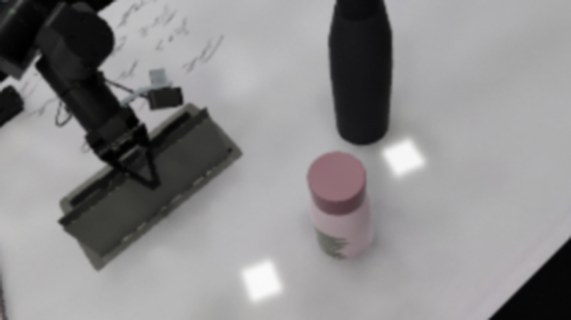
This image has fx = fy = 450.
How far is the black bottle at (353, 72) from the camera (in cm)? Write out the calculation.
Real span: about 6.9 cm
Endpoints: (330, 74), (391, 70)
Span in pixels = sqrt((391 - 330)^2 + (74 - 70)^2) = 61 px
Depth = focal length * real span / span in pixels = 450 * 6.9 / 61 = 50.9 cm
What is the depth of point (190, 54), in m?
0.843
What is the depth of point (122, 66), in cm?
87.7
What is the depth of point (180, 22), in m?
0.900
